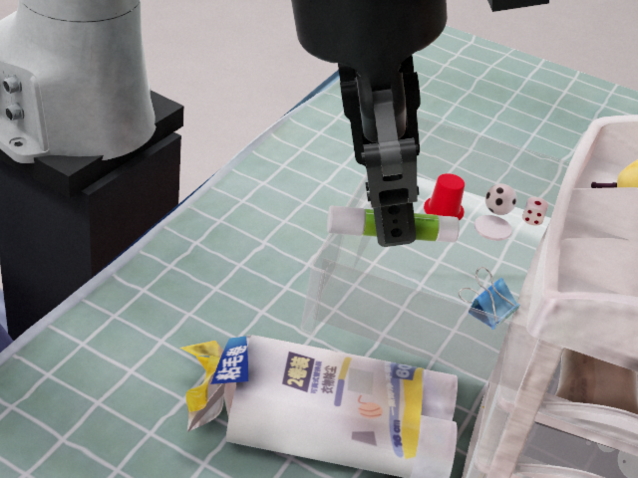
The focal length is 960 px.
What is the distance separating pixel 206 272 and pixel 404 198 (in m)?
0.379

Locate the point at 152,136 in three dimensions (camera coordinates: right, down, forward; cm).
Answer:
(-17.1, -10.5, 97.8)

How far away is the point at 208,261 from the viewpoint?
855mm

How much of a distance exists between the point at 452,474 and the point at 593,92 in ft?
2.108

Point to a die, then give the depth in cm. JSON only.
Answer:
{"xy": [533, 208], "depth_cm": 72.6}

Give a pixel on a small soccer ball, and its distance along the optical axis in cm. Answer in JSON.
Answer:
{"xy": [501, 196], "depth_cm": 72.5}

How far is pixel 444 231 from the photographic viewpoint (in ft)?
1.808

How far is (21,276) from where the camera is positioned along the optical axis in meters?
1.053

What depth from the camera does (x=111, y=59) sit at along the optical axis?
2.874 feet

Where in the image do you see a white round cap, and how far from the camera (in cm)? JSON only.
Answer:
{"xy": [494, 224], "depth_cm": 72.6}

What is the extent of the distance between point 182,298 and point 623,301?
1.329ft

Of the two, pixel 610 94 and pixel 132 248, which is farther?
pixel 610 94

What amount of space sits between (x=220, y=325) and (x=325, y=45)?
390 mm

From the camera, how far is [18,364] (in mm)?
734

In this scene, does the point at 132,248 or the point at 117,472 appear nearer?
the point at 117,472

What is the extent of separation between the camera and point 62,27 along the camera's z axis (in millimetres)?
844

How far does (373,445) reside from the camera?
0.670m

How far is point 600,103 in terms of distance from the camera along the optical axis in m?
1.165

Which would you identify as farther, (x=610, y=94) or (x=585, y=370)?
(x=610, y=94)

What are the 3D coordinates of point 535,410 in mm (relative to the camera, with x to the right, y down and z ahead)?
(132, 105, 588)
